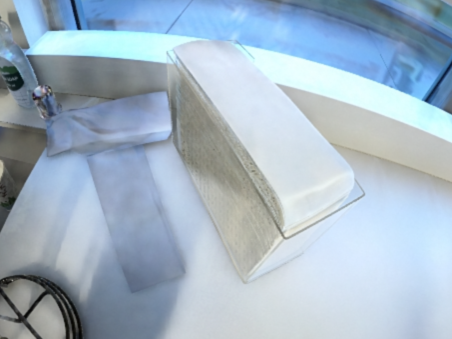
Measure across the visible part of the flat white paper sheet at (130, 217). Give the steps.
Actual span ≈ 8.5 cm
Edges: (107, 225), (163, 207)
Apparent span = sqrt((163 - 107)^2 + (225 - 207)^2) = 59 px
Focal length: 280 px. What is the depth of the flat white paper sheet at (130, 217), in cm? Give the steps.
Distance from the camera = focal length * actual span / apparent span = 280 * 8.5 / 59 = 40.3 cm
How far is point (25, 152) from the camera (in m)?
0.597
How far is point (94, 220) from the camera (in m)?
0.394
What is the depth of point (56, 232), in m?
0.381
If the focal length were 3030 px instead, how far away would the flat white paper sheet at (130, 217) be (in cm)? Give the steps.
Distance from the camera = focal length * actual span / apparent span = 3030 * 8.5 / 59 = 436.5 cm
